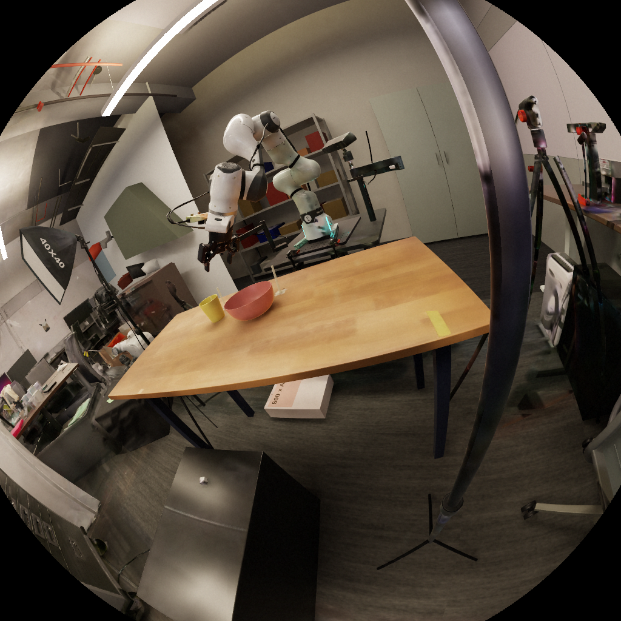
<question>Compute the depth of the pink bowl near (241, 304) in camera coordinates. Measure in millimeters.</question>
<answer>Roughly 825 mm.</answer>
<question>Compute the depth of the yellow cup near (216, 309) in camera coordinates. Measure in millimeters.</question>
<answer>Roughly 818 mm.</answer>
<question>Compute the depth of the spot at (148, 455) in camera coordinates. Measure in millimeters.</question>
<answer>Roughly 1312 mm.</answer>
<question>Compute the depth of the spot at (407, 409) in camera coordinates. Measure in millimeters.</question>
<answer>Roughly 1072 mm.</answer>
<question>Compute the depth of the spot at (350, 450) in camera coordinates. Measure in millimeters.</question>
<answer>Roughly 998 mm.</answer>
